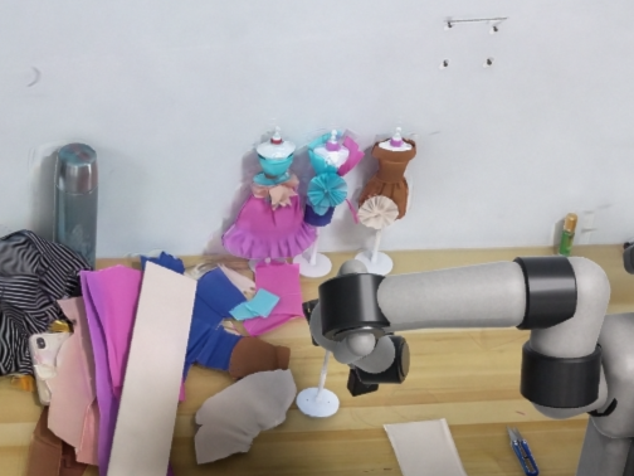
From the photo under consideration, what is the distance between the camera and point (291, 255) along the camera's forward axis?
11.071 ft

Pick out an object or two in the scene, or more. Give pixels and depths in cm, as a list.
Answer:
- white mannequin [311, 403]: 318.2 cm
- phone case [44, 345]: 320.7 cm

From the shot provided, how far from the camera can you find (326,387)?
3.22 m

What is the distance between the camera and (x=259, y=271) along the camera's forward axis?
3406 mm

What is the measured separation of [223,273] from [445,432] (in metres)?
0.46

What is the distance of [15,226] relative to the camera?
131.67 inches

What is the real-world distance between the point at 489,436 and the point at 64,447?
622mm

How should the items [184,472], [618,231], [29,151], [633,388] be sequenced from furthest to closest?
[618,231], [29,151], [184,472], [633,388]

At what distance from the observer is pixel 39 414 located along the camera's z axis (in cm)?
311.7

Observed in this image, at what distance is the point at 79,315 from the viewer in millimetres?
3242

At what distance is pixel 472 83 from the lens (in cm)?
331.2

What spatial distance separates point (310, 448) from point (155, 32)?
0.65 metres

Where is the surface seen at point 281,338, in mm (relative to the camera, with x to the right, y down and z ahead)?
(-55, 153, 3298)

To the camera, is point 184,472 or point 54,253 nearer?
point 184,472

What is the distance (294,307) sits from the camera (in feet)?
10.98

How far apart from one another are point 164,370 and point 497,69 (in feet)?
2.26

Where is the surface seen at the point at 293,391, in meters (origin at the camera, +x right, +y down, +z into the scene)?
(-0.034, 0.226, 3.183)

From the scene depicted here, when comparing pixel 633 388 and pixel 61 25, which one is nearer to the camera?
pixel 633 388
